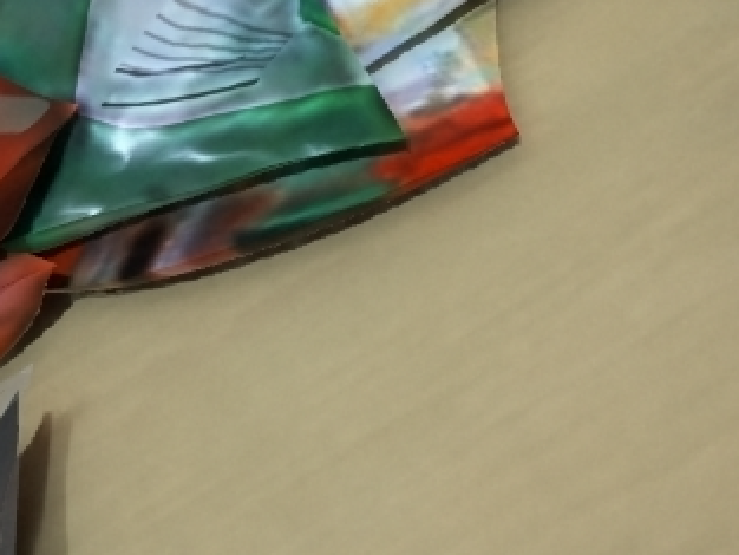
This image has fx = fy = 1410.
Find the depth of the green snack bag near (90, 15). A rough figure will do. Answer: around 43 centimeters
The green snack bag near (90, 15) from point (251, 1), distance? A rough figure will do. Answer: around 5 centimeters
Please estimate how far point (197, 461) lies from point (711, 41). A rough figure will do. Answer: around 21 centimeters
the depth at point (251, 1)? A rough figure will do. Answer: around 44 centimeters
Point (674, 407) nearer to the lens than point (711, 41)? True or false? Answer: true
